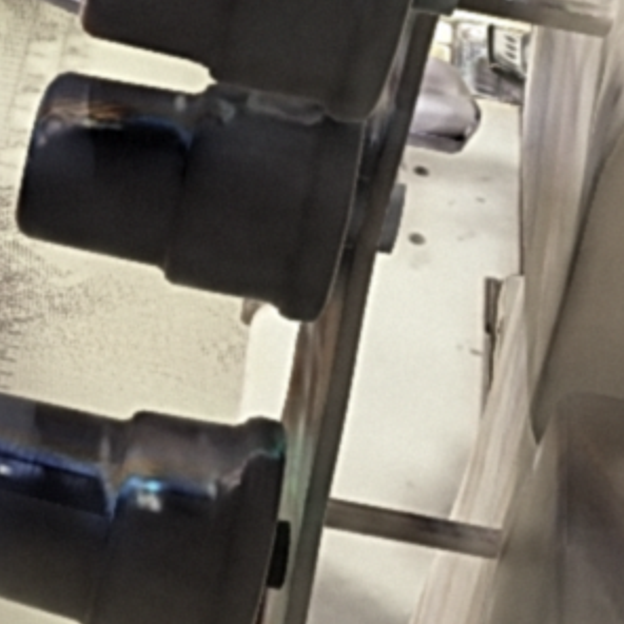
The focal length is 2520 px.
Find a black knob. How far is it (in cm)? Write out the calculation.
Position in the image: (239, 171)
Edge pixels: (33, 128), (358, 228)
Apparent span = √((358 − 33)² + (228 − 128)²) = 340 px
True span ≈ 3.7 cm
Depth = focal length × true span / apparent span = 2520 × 3.7 / 340 = 27.4 cm
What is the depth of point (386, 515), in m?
0.326
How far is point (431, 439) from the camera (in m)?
0.486
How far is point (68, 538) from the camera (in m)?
0.279
